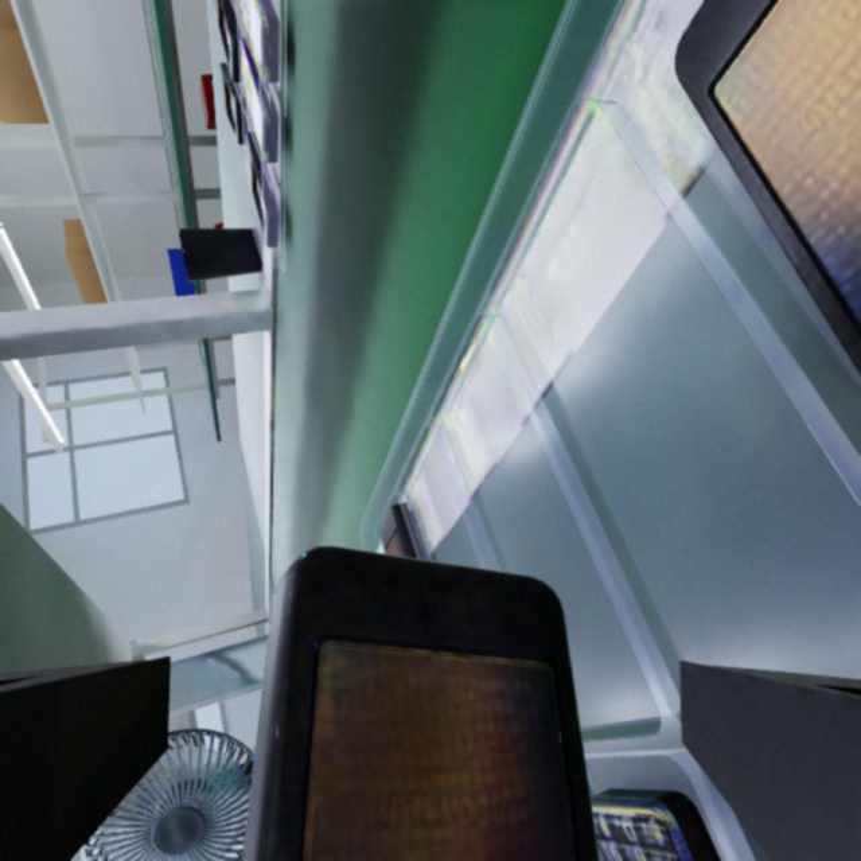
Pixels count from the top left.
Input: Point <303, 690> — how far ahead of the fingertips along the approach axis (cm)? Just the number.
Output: 1.2
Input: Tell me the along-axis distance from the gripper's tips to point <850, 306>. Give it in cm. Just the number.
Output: 2.4
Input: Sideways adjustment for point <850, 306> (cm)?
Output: right: 7.4
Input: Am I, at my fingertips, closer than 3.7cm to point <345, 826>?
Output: yes
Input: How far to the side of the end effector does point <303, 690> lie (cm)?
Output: left: 1.8
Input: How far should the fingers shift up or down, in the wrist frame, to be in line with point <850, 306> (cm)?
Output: up: 6.4
